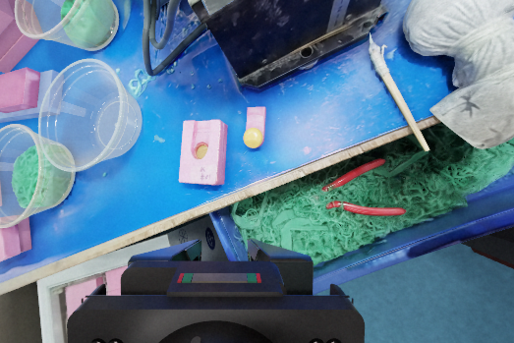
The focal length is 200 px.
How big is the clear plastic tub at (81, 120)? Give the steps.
Physical span ~ 13.1 cm
Edges: (54, 78), (112, 158)
Span in the image = sqrt((112 - 54)**2 + (158 - 78)**2) = 99 px
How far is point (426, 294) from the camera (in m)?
0.730
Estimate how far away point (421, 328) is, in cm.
72.4
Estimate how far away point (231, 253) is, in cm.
28.6
